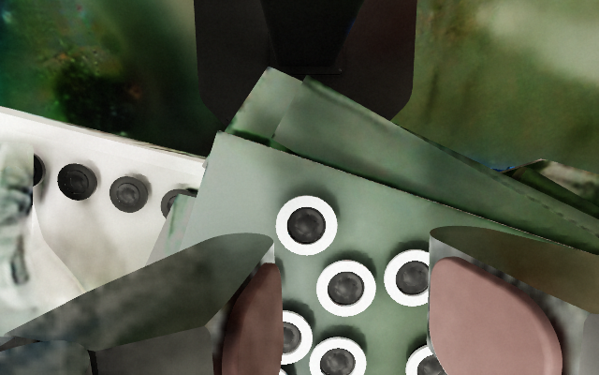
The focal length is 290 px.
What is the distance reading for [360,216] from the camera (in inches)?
5.27

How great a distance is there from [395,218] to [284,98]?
0.276ft

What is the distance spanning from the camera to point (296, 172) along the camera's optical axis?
0.428ft

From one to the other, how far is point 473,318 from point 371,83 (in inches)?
28.18

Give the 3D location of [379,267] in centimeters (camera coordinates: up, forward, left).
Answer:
(-3.8, 13.8, -3.8)

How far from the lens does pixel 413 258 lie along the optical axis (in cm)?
13.0

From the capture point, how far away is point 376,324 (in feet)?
0.47

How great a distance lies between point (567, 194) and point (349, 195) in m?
0.12

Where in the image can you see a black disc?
(83, 178)

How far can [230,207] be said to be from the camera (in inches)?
5.23

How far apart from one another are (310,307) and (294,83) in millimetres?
115

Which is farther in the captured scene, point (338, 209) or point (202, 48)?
point (202, 48)

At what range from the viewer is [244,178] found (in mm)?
131

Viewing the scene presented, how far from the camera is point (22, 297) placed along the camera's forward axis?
153 millimetres

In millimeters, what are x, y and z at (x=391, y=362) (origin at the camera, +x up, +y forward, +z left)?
(-87, 146, -46)

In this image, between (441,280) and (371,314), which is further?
(371,314)

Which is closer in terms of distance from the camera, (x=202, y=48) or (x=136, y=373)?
(x=136, y=373)

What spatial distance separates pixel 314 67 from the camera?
0.69 m
